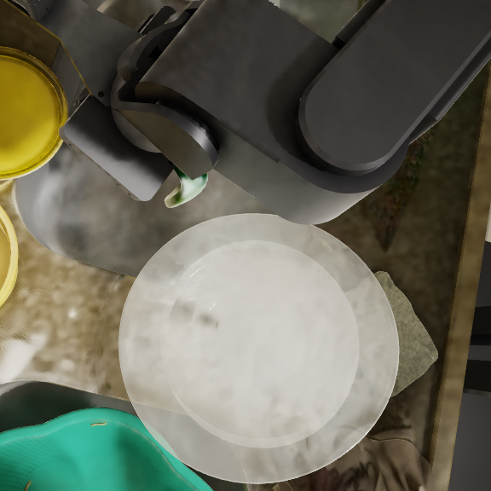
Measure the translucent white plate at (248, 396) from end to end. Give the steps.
Physical span ≈ 22.9 cm
Endpoints: (133, 408), (380, 285)
Span in the image = √((380 − 133)² + (408 − 285)²) = 276 px
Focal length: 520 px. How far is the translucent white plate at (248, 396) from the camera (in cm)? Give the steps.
Depth = focal length × physical span / span in the image = 520 × 22.9 / 276 = 43.1 cm
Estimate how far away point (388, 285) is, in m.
0.467
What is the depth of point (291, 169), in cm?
20.7
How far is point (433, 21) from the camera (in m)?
0.214
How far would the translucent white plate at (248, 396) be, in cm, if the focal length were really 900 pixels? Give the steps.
Depth = focal length × physical span / span in the image = 900 × 22.9 / 276 = 74.7 cm
